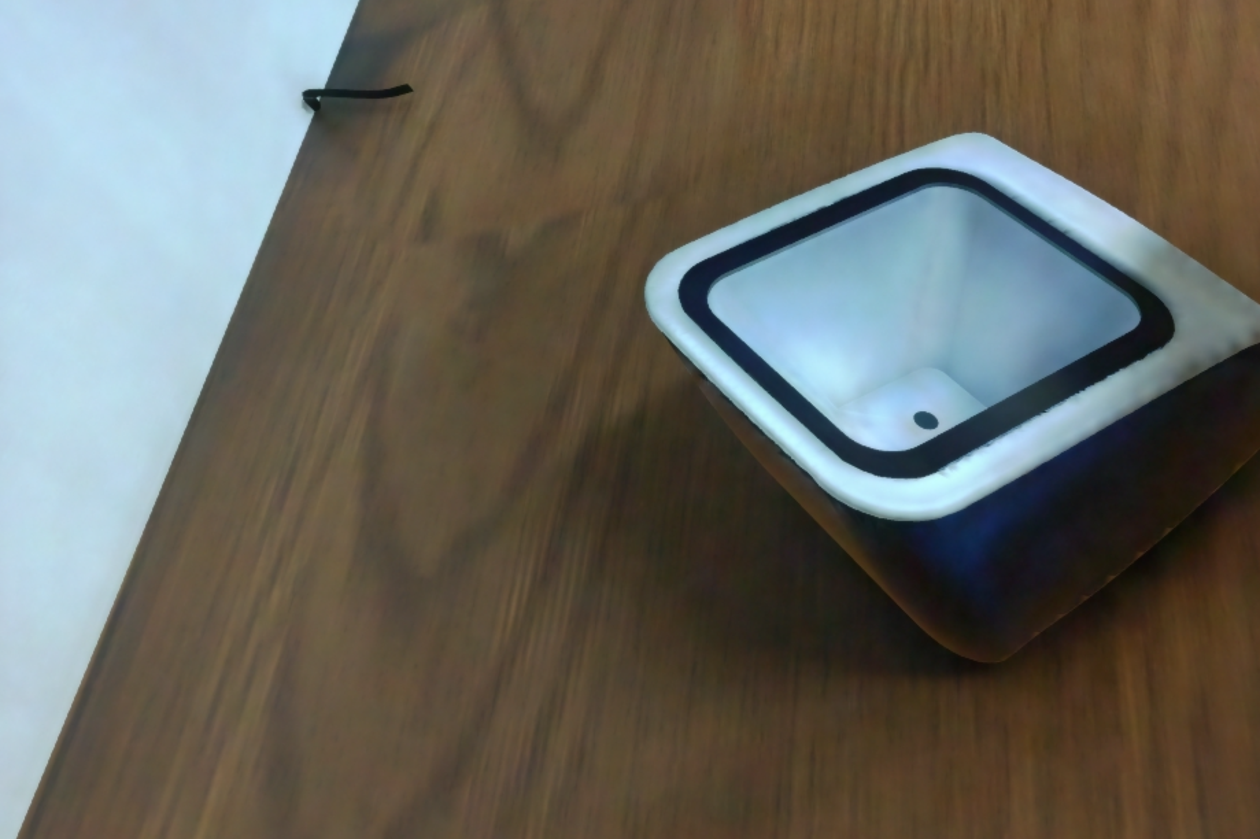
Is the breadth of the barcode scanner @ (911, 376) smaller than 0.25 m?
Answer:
yes
